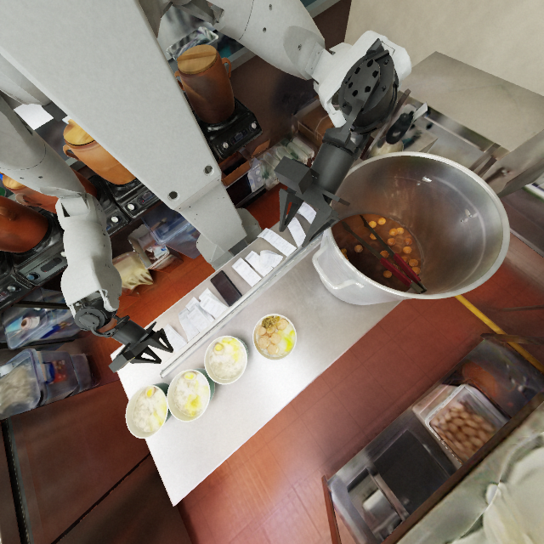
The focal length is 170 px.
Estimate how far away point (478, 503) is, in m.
0.67
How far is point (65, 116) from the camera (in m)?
0.32
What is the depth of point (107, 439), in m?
1.05
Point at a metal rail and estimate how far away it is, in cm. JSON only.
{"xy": [260, 287], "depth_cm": 73.9}
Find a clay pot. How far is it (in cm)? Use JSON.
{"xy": [212, 104], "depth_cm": 98.1}
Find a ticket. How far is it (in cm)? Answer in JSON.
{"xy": [216, 308], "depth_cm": 74.8}
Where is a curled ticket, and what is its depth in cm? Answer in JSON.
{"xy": [256, 264], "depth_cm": 78.9}
